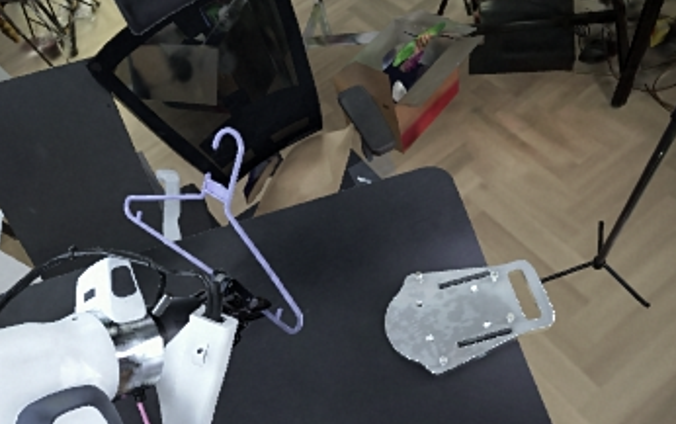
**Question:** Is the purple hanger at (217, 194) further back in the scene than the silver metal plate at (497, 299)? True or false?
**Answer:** false

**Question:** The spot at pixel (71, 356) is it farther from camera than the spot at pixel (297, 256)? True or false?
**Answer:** false

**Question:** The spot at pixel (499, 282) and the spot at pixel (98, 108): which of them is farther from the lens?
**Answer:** the spot at pixel (98, 108)

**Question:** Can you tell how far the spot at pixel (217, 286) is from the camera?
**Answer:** ~411 millimetres

